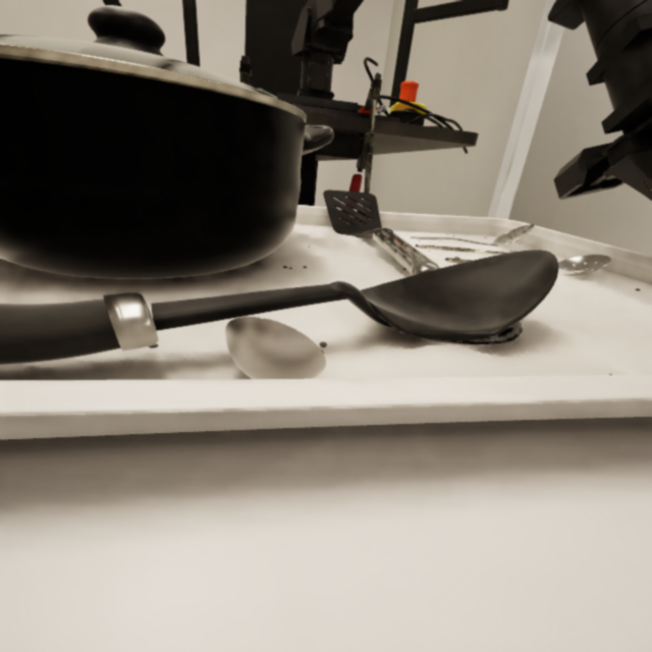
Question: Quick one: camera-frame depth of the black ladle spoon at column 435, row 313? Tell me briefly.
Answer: Approximately 0.203 meters.

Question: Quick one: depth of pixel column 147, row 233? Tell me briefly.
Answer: Approximately 0.195 meters.

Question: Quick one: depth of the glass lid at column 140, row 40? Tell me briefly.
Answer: Approximately 0.239 meters.

